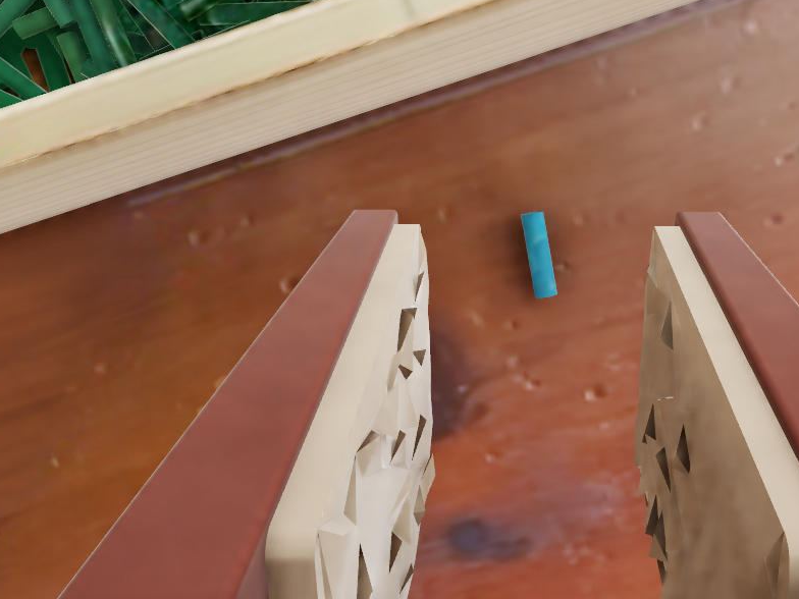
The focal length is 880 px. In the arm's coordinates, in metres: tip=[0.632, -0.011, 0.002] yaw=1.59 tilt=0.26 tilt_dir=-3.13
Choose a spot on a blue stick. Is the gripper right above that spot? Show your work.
Blue stick: pixel (535, 232)
Where the gripper would land: (526, 252)
Offset right in the image: about 0.001 m
Offset up in the image: about 0.004 m
Image right, in the arm's axes = (cos(yaw), sin(yaw)) = (cos(1.59), sin(1.59)) = (-0.019, 1.000)
Image up, in the arm's axes = (-sin(yaw), cos(yaw)) = (-1.000, -0.019)
Move = offset right * image right + offset up * image up = 0.001 * (-0.019, 1.000) + 0.004 * (-1.000, -0.019) = (-0.004, 0.001) m
Goal = tip + move = (0.632, -0.011) + (-0.004, 0.001) = (0.628, -0.010) m
Distance to move = sqrt((-0.004)^2 + 0.001^2) = 0.004 m
Lined up (within 0.02 m)? 0.004 < 0.02, so yes
